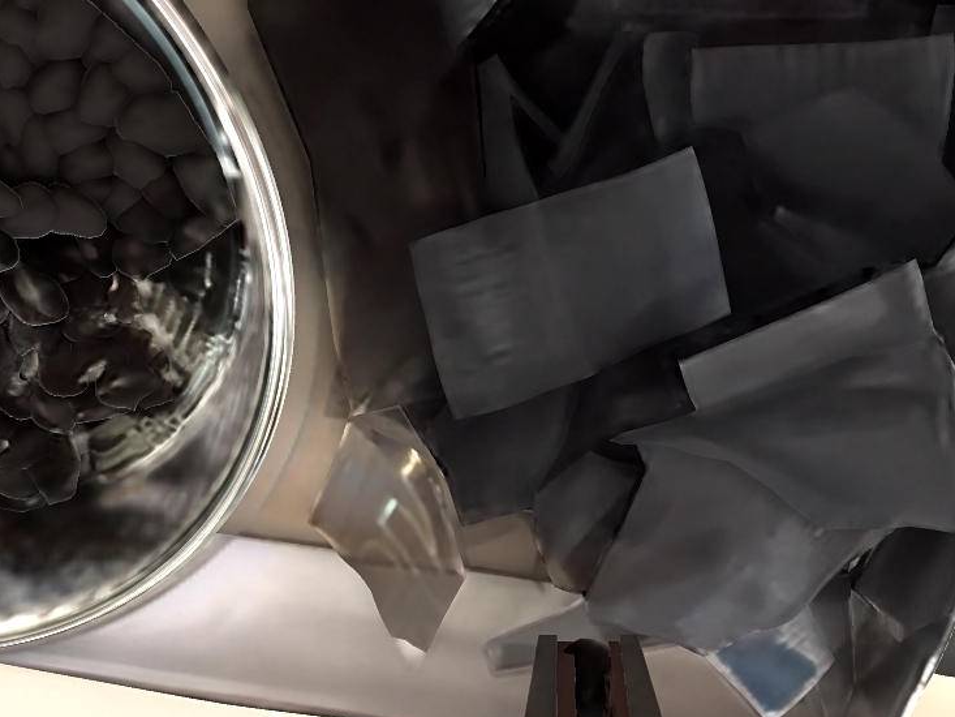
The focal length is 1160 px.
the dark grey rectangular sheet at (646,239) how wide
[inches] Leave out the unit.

1.6

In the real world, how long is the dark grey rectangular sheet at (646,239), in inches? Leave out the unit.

2.7

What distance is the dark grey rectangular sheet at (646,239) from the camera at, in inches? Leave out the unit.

9.7

